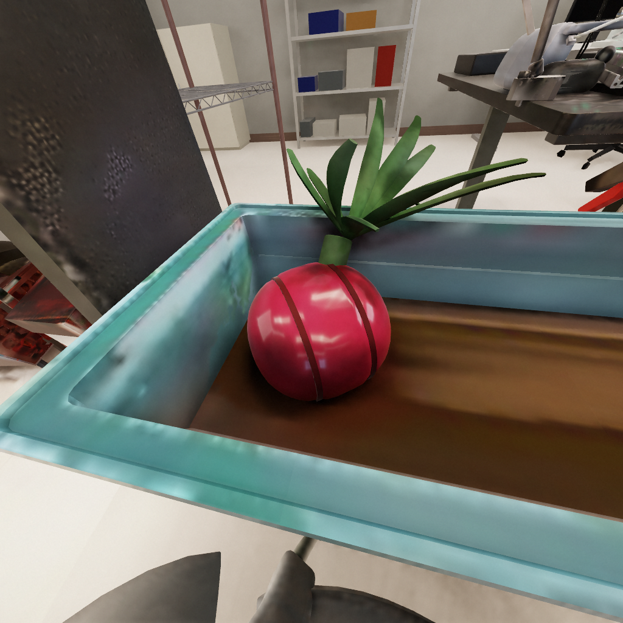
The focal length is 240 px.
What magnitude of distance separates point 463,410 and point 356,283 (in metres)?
0.051

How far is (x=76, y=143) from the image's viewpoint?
0.217ft

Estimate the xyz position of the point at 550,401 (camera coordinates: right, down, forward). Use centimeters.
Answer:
(7.4, 2.8, 7.4)

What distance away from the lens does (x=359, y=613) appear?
0.211 m

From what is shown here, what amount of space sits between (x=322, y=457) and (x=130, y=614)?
0.115m

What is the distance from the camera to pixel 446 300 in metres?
0.110

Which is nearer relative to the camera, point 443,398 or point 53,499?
point 443,398

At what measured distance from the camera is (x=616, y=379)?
7.8 centimetres

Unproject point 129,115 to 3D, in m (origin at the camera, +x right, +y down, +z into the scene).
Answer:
(-0.061, -0.065, 0.080)

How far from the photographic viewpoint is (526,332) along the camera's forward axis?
94 millimetres

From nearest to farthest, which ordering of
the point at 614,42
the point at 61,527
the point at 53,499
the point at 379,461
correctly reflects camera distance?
1. the point at 379,461
2. the point at 614,42
3. the point at 61,527
4. the point at 53,499

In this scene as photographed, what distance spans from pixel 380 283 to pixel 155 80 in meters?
0.117

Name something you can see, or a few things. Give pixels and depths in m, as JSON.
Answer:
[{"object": "red round vegetable toy", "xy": [342, 329], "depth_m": 0.066}]

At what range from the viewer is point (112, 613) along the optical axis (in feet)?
0.312

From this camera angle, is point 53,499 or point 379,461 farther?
point 53,499

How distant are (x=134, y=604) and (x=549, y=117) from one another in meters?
0.696

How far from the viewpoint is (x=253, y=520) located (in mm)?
30

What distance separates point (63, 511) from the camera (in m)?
0.635
